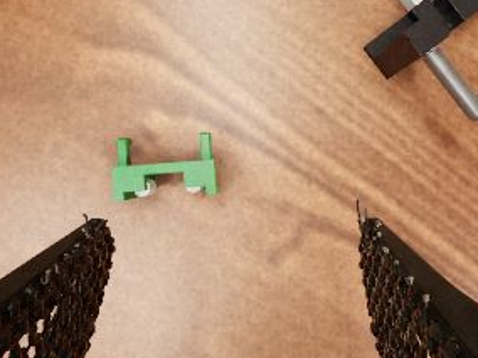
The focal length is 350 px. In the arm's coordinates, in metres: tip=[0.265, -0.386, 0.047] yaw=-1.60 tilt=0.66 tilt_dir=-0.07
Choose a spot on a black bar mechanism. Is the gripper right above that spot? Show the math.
Black bar mechanism: pixel (448, 0)
Where the gripper would land: (246, 199)
Gap right in the image ≈ 0.127 m
Gap up in the image ≈ 0.125 m
Image right, in the arm's axes = (cos(yaw), sin(yaw)) = (cos(-1.60), sin(-1.60)) = (-0.029, -1.000)
Image up, in the arm's axes = (-sin(yaw), cos(yaw)) = (1.000, -0.029)
Move = gap right × image right + gap up × image up = 0.127 × (-0.029, -1.000) + 0.125 × (1.000, -0.029) = (0.121, -0.131) m
Goal = tip + move = (0.265, -0.386) + (0.121, -0.131) = (0.386, -0.517) m
Length of the move = √(0.121² + (-0.131)²) = 0.178 m
Lined up (within 0.02 m)? 0.178 ≥ 0.02, so no
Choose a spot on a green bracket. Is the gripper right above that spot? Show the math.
Green bracket: pixel (138, 175)
Where the gripper would land: (246, 199)
Gap right in the image ≈ -0.059 m
Gap up in the image ≈ 0.015 m
Image right, in the arm's axes = (cos(yaw), sin(yaw)) = (cos(-1.60), sin(-1.60)) = (-0.029, -1.000)
Image up, in the arm's axes = (-sin(yaw), cos(yaw)) = (1.000, -0.029)
Move = gap right × image right + gap up × image up = -0.059 × (-0.029, -1.000) + 0.015 × (1.000, -0.029) = (0.017, 0.059) m
Goal = tip + move = (0.265, -0.386) + (0.017, 0.059) = (0.282, -0.327) m
Length of the move = √(0.017² + 0.059²) = 0.061 m
Lined up (within 0.02 m)? 0.061 ≥ 0.02, so no
